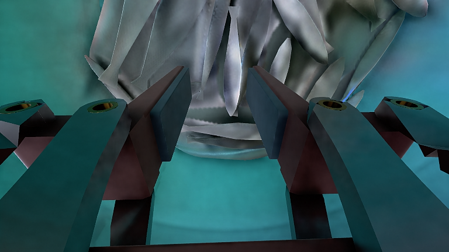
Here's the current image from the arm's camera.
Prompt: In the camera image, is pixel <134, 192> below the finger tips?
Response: Yes.

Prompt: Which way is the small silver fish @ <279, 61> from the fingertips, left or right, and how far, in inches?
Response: Probably 1.6 inches to the right.

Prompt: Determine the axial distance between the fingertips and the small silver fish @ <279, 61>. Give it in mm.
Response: 13 millimetres ahead.

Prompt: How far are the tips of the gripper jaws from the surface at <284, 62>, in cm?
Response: About 4.6 centimetres straight-line.

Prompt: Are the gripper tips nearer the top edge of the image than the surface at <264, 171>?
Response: Yes.

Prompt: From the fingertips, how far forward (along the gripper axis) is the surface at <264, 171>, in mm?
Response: 15 millimetres from the fingertips.

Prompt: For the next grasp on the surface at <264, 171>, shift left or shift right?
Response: From what I can see, right.

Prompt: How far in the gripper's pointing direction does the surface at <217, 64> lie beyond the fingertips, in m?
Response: 0.025 metres forward.

